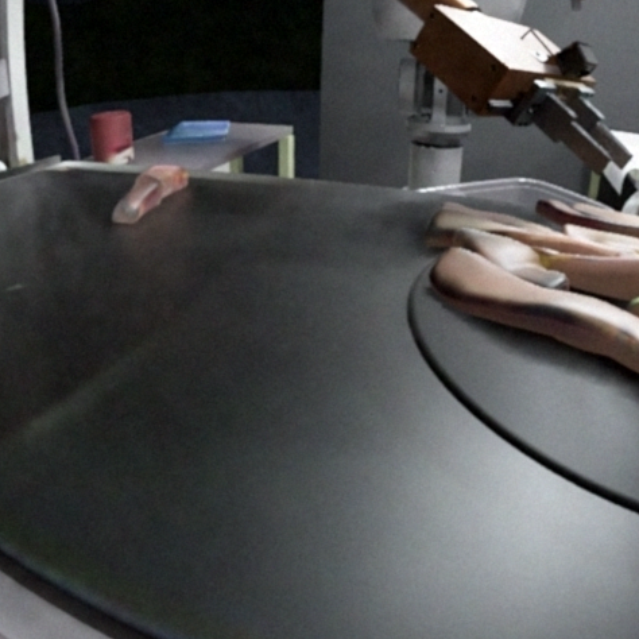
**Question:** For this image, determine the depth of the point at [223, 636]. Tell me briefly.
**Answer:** Maybe 96 millimetres.

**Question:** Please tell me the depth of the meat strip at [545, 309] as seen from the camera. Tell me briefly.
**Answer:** Depth: 196 millimetres.

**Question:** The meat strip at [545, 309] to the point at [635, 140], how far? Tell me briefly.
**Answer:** Roughly 1408 millimetres in a straight line.

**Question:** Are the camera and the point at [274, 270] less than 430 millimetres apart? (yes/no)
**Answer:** Yes

